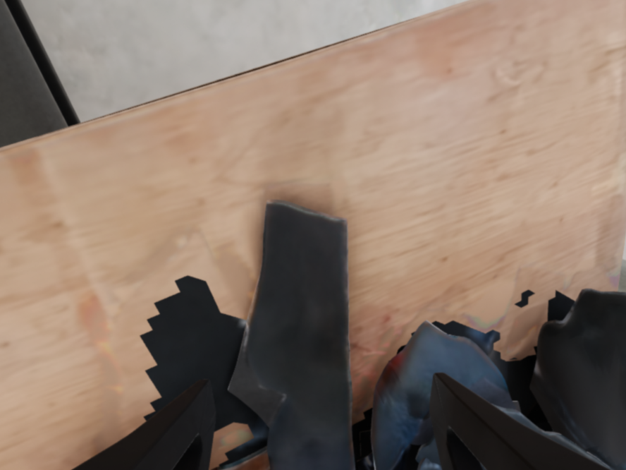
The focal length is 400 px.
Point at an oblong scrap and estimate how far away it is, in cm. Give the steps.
Pixel: (313, 339)
Edge pixels: (239, 355), (349, 351)
Apparent size = √((349 − 239)² + (355 − 351)²) = 110 px
Actual size ≈ 3.7 cm
Distance from the camera = focal length × actual size ÷ apparent size = 400 × 3.7 ÷ 110 = 13.5 cm
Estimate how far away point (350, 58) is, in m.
0.111
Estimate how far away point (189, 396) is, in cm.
9.9
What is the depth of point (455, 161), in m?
0.137
